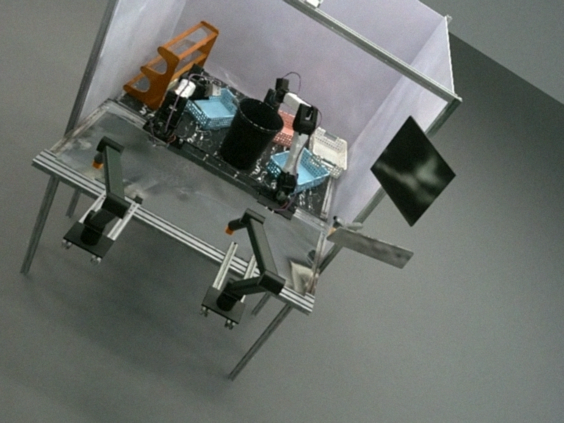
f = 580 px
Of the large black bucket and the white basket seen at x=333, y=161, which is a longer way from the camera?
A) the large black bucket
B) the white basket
B)
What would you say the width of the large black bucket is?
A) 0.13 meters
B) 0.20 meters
B)
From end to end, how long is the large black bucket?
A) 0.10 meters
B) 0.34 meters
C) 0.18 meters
B)
